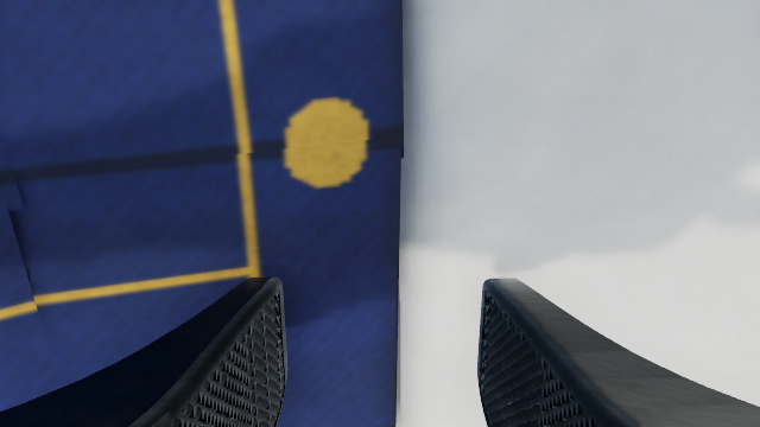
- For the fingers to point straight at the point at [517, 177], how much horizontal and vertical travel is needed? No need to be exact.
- 3 centimetres right and 2 centimetres up
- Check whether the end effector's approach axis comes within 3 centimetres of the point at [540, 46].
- No
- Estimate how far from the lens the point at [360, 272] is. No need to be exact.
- 12 centimetres
